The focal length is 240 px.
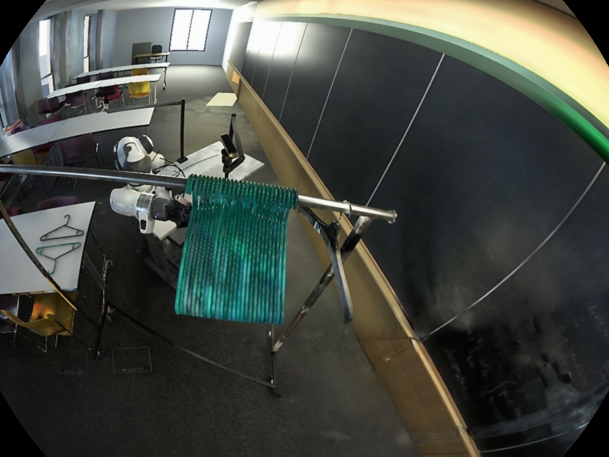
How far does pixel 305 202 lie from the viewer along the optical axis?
0.52 meters

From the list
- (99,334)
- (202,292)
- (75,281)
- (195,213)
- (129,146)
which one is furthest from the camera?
(99,334)

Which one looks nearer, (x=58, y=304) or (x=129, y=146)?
(x=129, y=146)

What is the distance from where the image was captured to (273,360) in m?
1.53

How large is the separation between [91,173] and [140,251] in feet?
5.77

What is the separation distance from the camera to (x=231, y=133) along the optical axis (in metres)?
1.45

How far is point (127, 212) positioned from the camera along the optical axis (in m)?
0.61

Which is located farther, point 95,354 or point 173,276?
point 173,276

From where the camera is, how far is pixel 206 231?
0.52 meters

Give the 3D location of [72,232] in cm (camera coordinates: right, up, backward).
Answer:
(-157.7, -3.0, -106.4)

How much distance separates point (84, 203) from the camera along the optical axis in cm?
124.7

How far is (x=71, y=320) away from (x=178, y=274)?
1.03m

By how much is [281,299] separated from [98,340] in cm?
173.8

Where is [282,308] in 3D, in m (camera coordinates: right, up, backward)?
(-0.048, -0.177, -0.505)

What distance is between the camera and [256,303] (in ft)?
1.62

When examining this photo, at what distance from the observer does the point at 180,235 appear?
5.802 ft

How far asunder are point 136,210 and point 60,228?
126.6 cm
